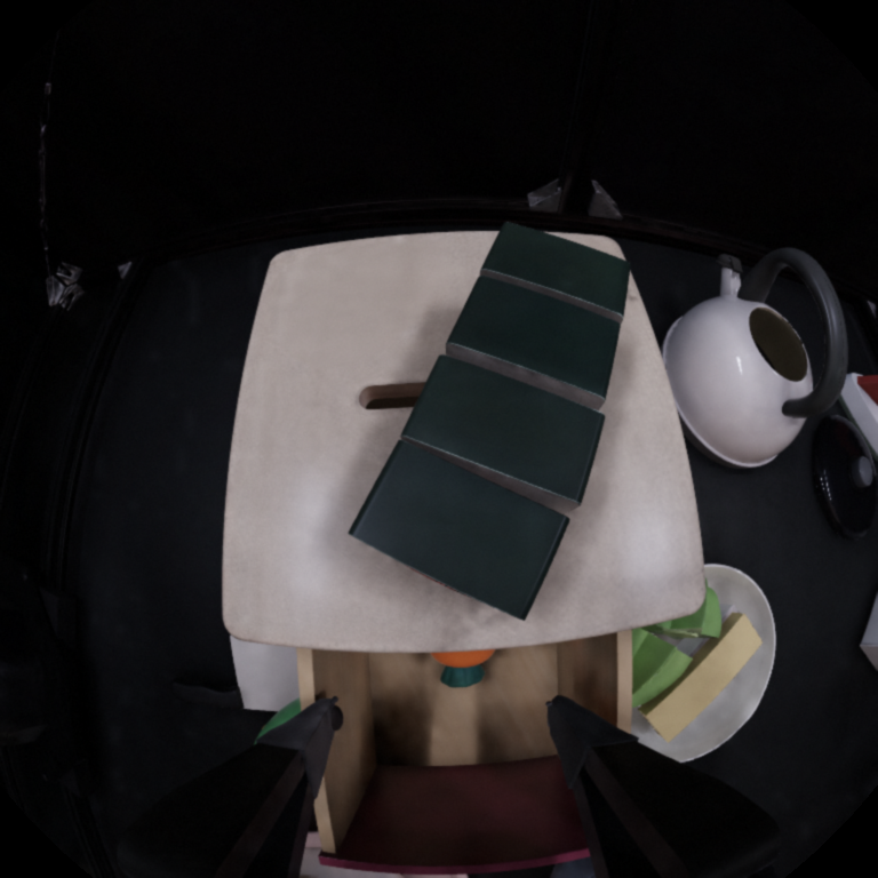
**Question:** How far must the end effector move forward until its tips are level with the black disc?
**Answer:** 11.3cm

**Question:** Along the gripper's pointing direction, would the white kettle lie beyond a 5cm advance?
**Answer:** Yep

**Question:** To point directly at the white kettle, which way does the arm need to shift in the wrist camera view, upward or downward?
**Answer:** Up

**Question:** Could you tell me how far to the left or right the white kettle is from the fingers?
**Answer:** 17.0cm right

